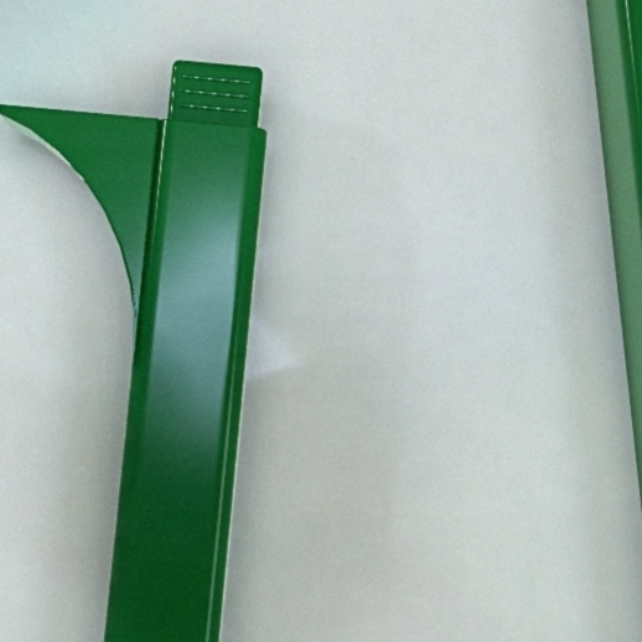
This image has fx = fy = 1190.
> Please tell me the depth of the spot at [232, 315] as seen from the camera. Give it in metres. Format: JSON
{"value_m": 0.197}
> Please tell me the depth of the spot at [139, 518] as seen from the camera. Give it in metres. Format: JSON
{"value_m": 0.194}
> Please tell me the depth of the green leg post located at [171, 186] as seen from the camera. Give it in metres. Format: JSON
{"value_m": 0.199}
> Please tell me the depth of the spot at [169, 304] as seen from the camera. Give it in metres. Format: JSON
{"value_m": 0.197}
> Please tell me the depth of the spot at [29, 117] as seen from the camera. Give it in metres. Format: JSON
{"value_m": 0.199}
> Please tell me the depth of the spot at [131, 139] as seen from the camera. Give it in metres. Format: JSON
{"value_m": 0.199}
> what depth is the spot at [217, 388] at
Give it in metres. Format: JSON
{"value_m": 0.196}
> What distance is the spot at [145, 279] from the camera at in metres? Format: JSON
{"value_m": 0.198}
